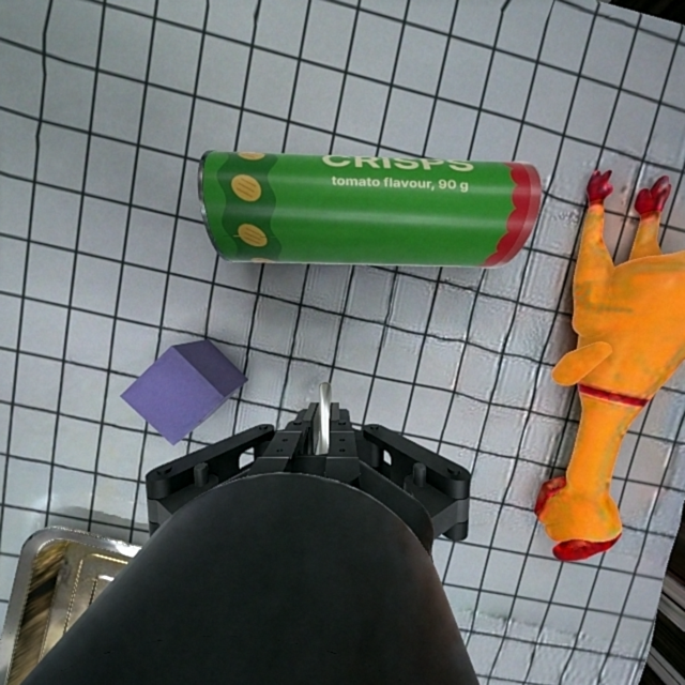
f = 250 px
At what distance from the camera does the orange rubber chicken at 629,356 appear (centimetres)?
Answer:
about 18.6 cm
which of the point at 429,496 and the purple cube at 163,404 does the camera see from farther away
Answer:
the purple cube at 163,404
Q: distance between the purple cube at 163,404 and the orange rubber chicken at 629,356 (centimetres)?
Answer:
about 34.1 cm
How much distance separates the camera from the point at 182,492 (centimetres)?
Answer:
about 9.7 cm
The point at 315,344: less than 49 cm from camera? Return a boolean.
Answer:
true
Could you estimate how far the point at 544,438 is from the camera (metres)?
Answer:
about 0.240 m
